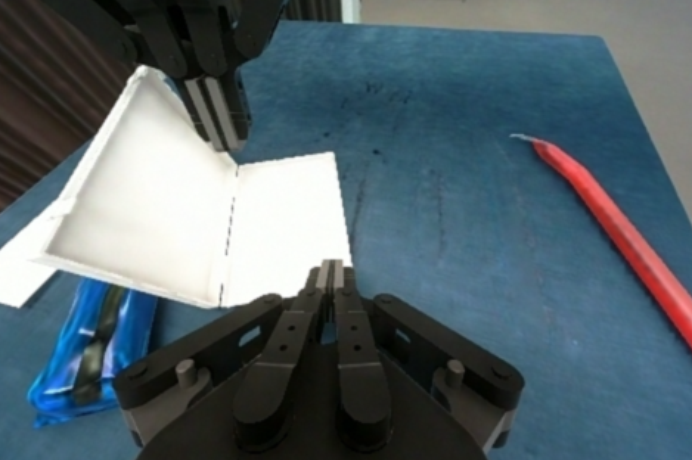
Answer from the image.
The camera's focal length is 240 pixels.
The end effector points straight at the long red stick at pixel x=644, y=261 after shifting 20.9 centimeters to the right and 0.6 centimeters up.
The lateral and vertical move bringing the gripper in line with the flat white case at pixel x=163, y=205 is 10.8 centimeters to the left and 4.4 centimeters up.
Counting only the direction the gripper points, the long red stick is ahead of the jaw tips by 1.0 centimeters.
To line up with the spot at pixel x=152, y=322, the gripper must shift left.
The sideways and vertical offset from the gripper's axis to the spot at pixel x=391, y=193 is 5.0 centimeters to the right and 4.0 centimeters up.
The lateral move that lines the hand up with the spot at pixel x=614, y=223 is 20.7 centimeters to the right.
From the lens, the flat white case is about 15.3 centimeters away.
